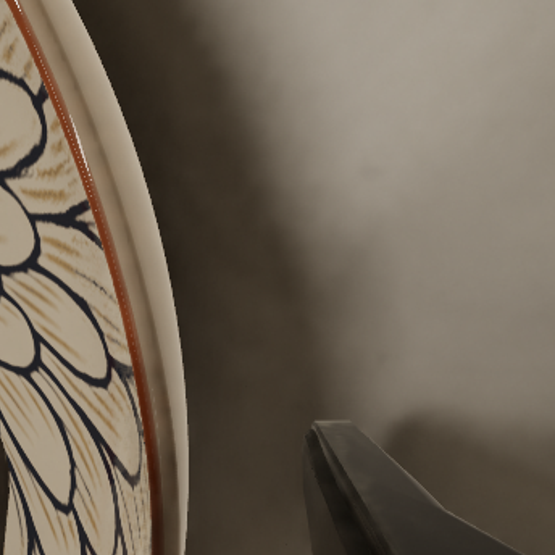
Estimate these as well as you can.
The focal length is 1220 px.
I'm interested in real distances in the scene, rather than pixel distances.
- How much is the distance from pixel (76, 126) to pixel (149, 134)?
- around 0.048 m
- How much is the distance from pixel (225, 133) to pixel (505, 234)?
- around 0.042 m
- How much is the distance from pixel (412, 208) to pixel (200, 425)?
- around 0.058 m
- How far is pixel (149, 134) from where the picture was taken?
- around 0.173 m
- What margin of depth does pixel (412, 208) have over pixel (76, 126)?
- around 0.023 m
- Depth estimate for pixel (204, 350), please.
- around 0.182 m
